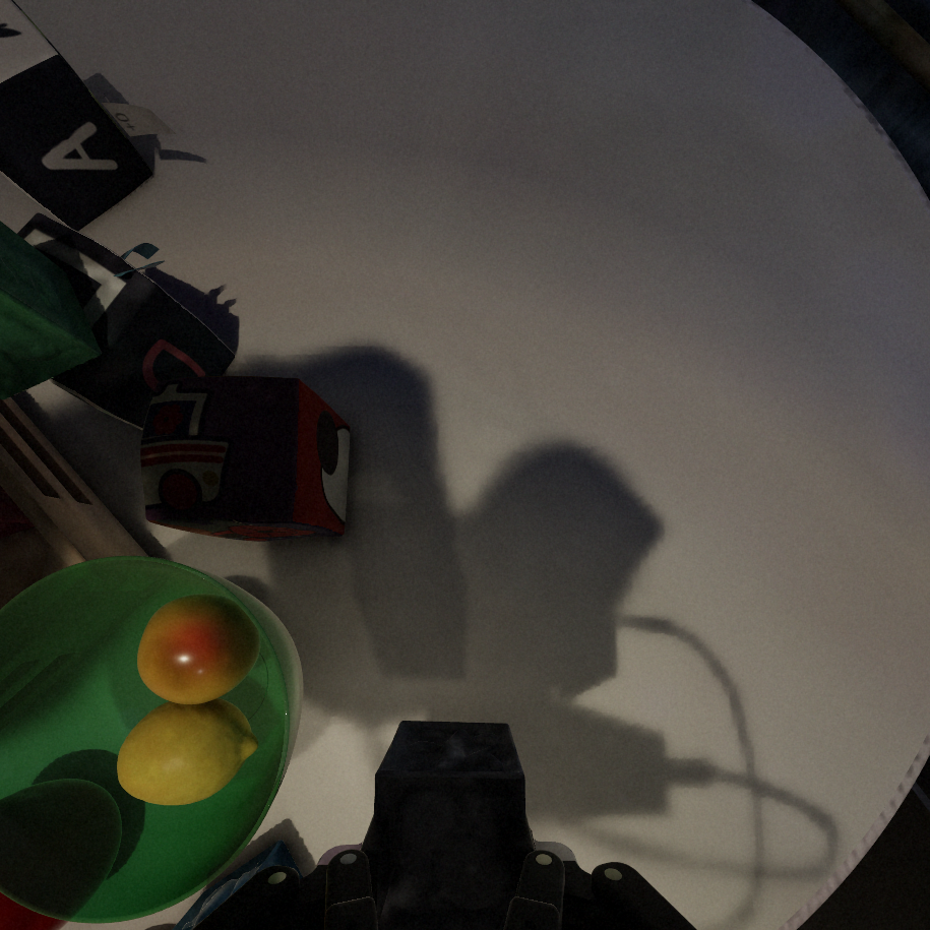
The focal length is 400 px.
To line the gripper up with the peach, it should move 122 mm left and 62 mm up.
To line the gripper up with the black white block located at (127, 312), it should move 171 mm left and 233 mm up.
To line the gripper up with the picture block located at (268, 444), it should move 90 mm left and 160 mm up.
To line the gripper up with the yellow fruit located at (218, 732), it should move 126 mm left and 15 mm up.
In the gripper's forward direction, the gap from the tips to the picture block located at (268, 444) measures 11 mm.
